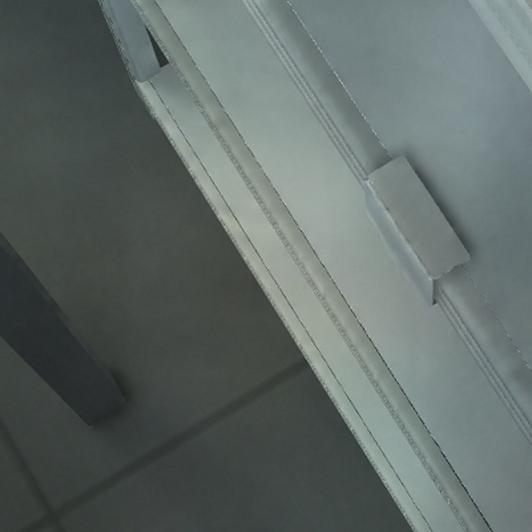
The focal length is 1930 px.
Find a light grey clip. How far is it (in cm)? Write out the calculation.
Pixel: (410, 226)
Edge pixels: (375, 171), (442, 275)
Span in pixels = √((442 − 375)² + (275 − 171)²) = 124 px
Physical span ≈ 6.0 cm
Depth = focal length × physical span / span in pixels = 1930 × 6.0 / 124 = 93.4 cm
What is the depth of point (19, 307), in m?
1.70
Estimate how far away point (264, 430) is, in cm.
221.0
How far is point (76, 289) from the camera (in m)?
2.27
